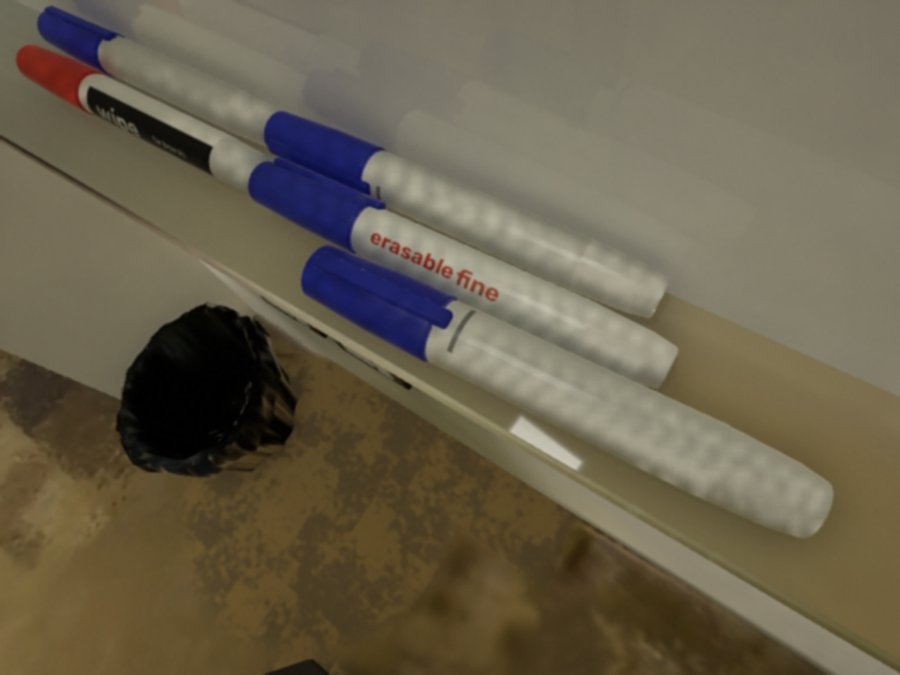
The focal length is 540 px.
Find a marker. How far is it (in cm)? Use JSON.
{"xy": [532, 360], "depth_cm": 13.2}
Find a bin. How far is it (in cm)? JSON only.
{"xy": [227, 395], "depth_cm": 100.8}
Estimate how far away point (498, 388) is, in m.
0.137
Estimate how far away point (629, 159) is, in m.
0.120
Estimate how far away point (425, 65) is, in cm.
13.3
